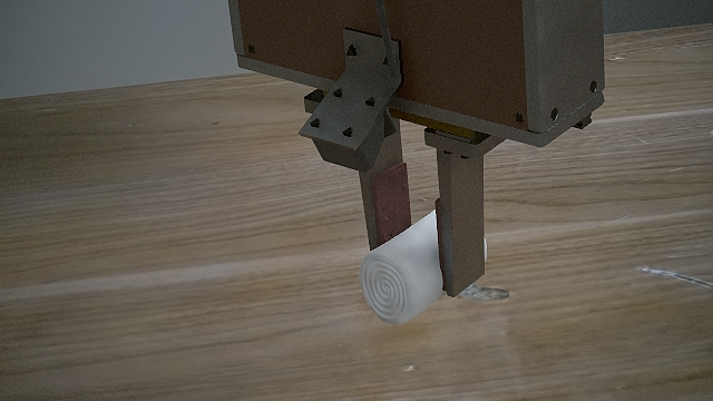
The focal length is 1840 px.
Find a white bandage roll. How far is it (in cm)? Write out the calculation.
Position in the image: (410, 279)
Edge pixels: (390, 239), (432, 304)
Size in pixels = sqrt((432 - 390)^2 + (304 - 239)^2) = 77 px
Actual size: about 3.2 cm
Distance = focal length * actual size / size in pixels = 1840 * 3.2 / 77 = 76.5 cm
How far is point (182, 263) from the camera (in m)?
0.945
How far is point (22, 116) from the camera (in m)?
1.096
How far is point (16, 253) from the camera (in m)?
0.964
